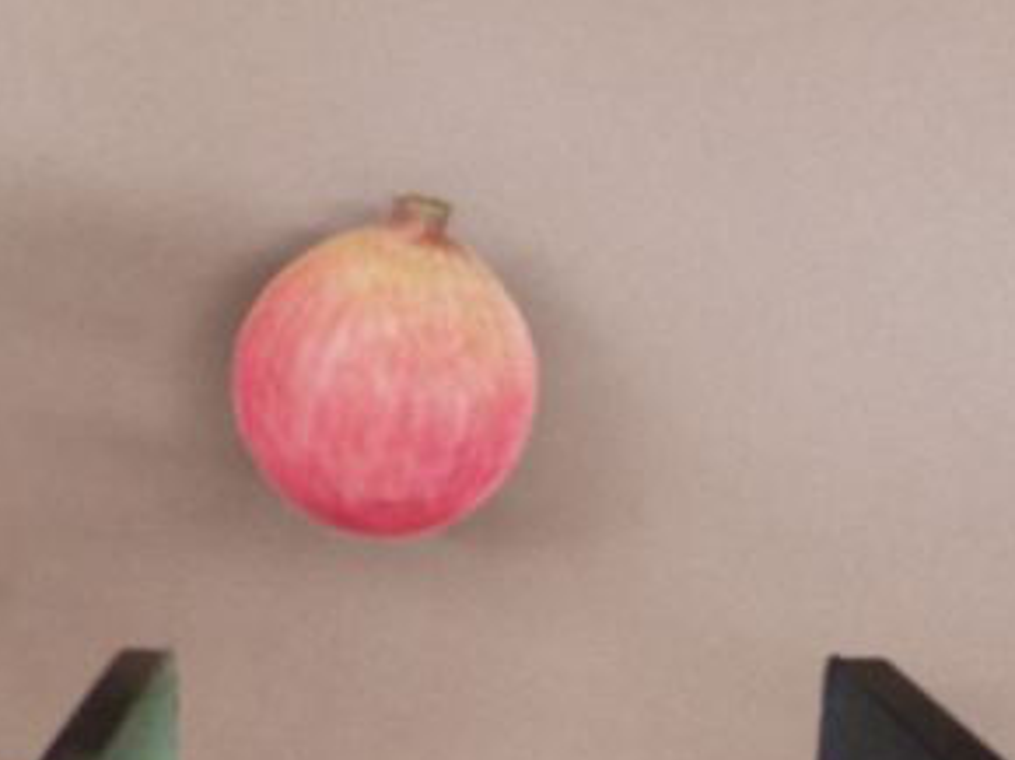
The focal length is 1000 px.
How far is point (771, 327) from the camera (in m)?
0.29
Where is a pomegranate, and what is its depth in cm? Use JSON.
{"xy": [369, 387], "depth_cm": 22.0}
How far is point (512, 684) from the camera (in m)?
0.32
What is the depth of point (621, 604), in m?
0.31
